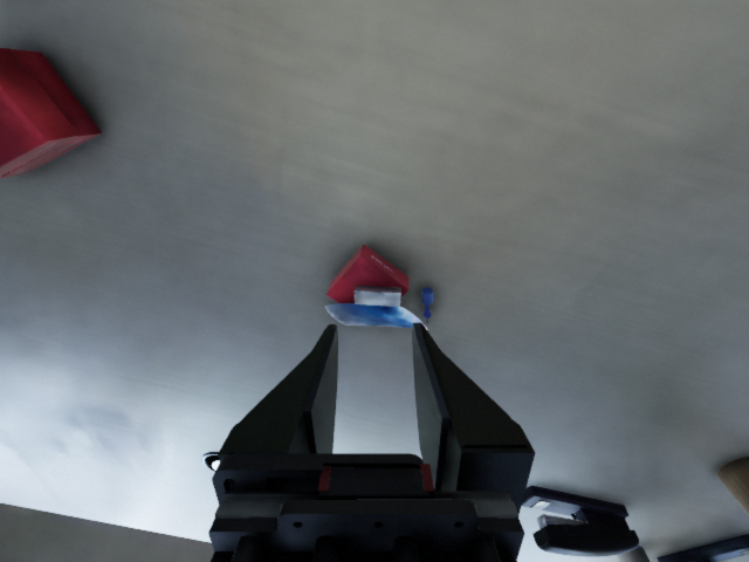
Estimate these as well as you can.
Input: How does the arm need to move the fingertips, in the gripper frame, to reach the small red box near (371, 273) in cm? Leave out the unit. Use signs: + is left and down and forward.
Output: [0.3, -2.9, 3.6]
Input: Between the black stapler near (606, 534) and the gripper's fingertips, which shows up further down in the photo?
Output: the black stapler near (606, 534)
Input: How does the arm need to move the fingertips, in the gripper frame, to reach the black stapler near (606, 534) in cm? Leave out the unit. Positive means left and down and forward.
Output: [-25.8, 29.1, 6.3]
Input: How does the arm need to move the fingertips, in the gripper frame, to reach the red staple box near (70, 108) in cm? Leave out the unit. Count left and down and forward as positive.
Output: [16.3, -12.1, 3.9]
